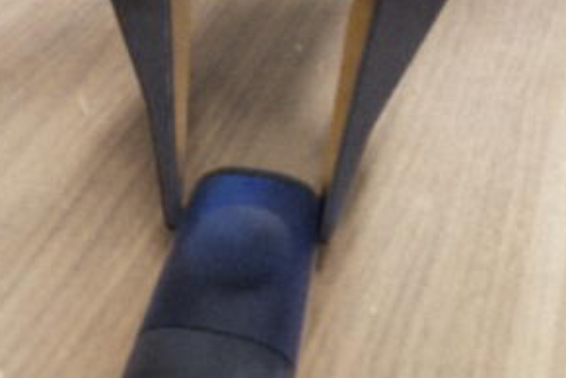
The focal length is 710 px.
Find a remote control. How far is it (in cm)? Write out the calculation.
Pixel: (257, 248)
Opposite edges: (169, 245), (312, 281)
Size in pixels = sqrt((312 - 169)**2 + (281 - 245)**2) = 147 px
Real size ~ 4.0 cm
Depth = focal length * real size / size in pixels = 710 * 4.0 / 147 = 19.3 cm
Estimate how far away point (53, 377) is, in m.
0.186
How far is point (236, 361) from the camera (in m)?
0.163
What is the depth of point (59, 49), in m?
0.300
